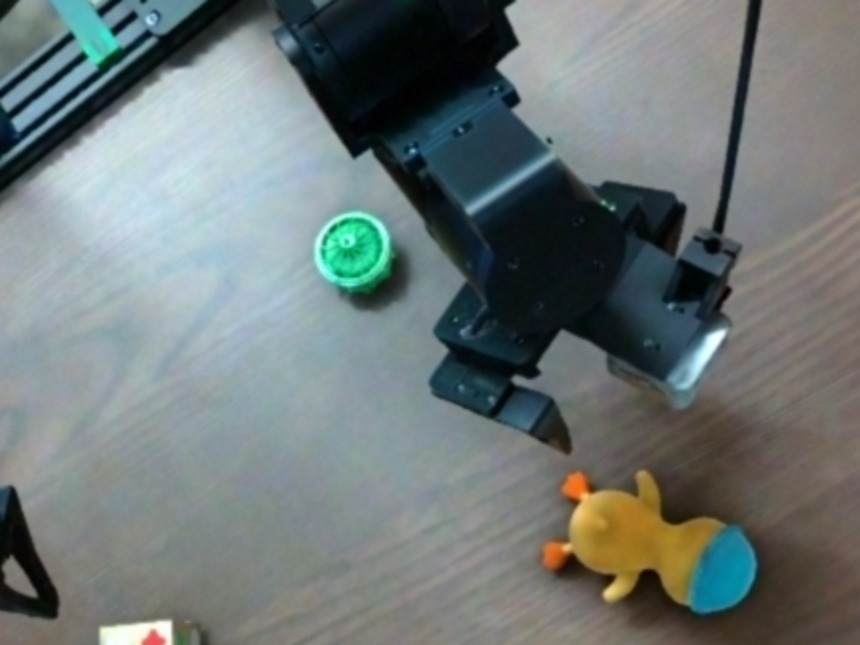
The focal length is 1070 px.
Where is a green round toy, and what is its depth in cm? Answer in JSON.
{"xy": [348, 240], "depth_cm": 69.2}
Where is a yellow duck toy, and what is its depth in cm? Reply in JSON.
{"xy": [627, 530], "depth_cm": 60.5}
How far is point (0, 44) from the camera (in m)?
1.76
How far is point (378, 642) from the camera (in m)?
0.68
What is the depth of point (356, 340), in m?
0.72
